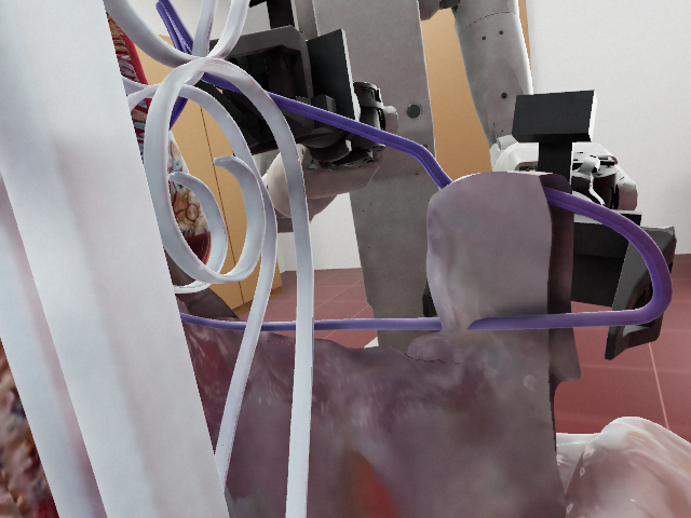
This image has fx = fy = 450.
How much distance separates the camera from the purple hanger @ column 595, row 319?
164 mm

How much distance separates the camera from the surface at column 343, row 110?
303 mm

How much distance separates the camera from the surface at column 542, row 272?
169 mm

How much distance separates the camera from the surface at column 581, row 438?
478 mm

How much distance separates the camera from the surface at column 470, row 220?
171 mm

How much distance separates the camera from the surface at column 265, row 458?
339 mm

